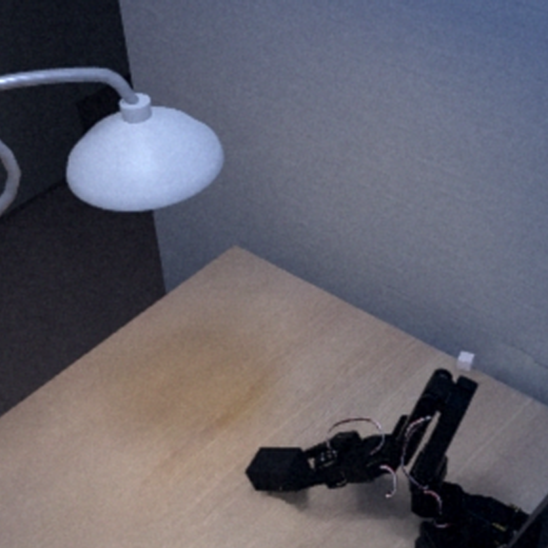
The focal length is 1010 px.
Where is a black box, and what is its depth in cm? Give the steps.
Position in the image: (284, 465)
Opposite edges: (278, 447), (278, 492)
Apparent span = 492 − 447 = 45 px
True span ≈ 6.1 cm
Distance = focal length × true span / apparent span = 1010 × 6.1 / 45 = 136.9 cm
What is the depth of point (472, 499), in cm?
124.0
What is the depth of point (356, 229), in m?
1.650
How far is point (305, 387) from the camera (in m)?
1.541
